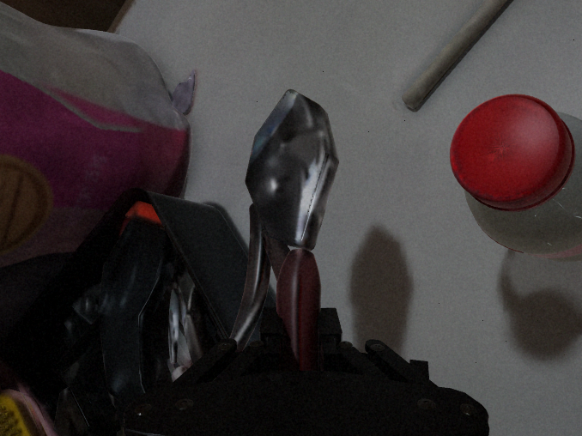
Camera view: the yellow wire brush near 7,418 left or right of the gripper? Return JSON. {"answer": "left"}
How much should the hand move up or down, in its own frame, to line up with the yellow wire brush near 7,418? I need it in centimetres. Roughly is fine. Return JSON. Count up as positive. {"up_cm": -17}
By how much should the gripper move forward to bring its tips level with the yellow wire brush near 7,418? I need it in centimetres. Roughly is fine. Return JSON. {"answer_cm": 17}
